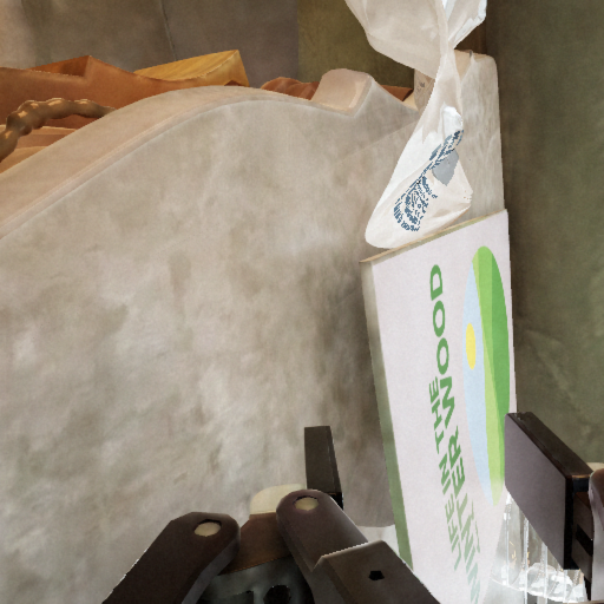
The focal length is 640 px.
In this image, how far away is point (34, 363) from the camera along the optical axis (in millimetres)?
110

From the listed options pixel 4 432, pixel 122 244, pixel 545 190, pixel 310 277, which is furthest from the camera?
pixel 545 190

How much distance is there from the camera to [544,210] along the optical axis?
0.373 m

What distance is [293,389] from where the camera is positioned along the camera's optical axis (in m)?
0.185

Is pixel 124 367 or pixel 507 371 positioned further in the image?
pixel 507 371

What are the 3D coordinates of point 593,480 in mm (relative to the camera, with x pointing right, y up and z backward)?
(56, -34, -121)

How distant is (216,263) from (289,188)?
0.126ft

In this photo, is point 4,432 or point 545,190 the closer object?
point 4,432

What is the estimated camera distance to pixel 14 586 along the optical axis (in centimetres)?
10.9

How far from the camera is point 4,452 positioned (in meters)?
0.106

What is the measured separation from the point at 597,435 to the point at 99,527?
1.222ft

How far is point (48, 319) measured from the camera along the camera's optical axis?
112mm

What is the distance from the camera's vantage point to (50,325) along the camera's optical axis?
112 millimetres

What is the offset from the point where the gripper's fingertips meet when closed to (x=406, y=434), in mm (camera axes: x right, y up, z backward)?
(2, -1, -26)

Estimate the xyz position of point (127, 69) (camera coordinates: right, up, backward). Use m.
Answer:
(-0.192, 0.258, -0.704)

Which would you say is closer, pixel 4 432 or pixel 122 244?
pixel 4 432

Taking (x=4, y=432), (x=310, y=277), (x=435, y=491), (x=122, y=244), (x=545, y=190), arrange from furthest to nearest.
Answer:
1. (x=545, y=190)
2. (x=435, y=491)
3. (x=310, y=277)
4. (x=122, y=244)
5. (x=4, y=432)

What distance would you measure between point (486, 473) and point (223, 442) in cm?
17.4

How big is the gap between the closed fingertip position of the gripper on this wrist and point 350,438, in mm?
54

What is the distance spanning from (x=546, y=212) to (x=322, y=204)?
22.6 centimetres

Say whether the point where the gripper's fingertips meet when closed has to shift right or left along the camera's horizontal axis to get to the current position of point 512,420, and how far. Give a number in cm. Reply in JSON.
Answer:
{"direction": "right", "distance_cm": 2.3}

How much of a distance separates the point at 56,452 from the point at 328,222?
0.365 feet

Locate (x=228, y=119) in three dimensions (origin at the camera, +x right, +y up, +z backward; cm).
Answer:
(-1.8, 4.4, -15.3)

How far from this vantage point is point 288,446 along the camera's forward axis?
0.606 feet

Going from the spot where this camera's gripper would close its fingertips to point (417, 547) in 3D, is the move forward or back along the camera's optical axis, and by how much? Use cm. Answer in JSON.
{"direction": "forward", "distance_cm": 2.6}

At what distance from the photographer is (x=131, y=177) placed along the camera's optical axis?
12.7 cm

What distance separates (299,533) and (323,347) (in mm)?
94
